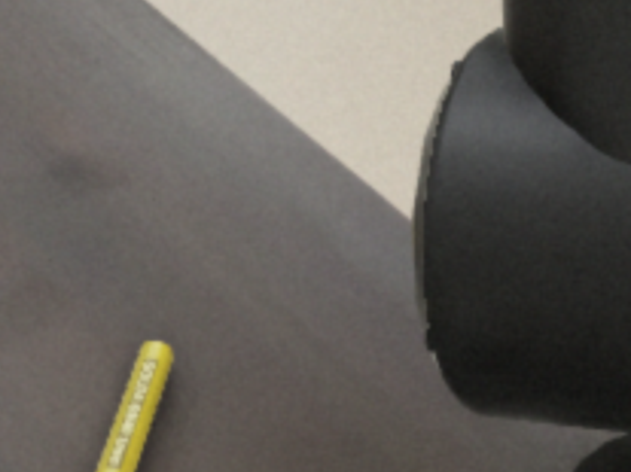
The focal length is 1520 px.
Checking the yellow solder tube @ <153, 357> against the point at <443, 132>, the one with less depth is the point at <443, 132>.
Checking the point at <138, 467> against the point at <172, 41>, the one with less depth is the point at <138, 467>.
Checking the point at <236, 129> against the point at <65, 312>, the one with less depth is the point at <65, 312>.
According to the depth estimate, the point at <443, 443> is 0.672 metres from the camera.
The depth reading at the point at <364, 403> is 0.674 metres.
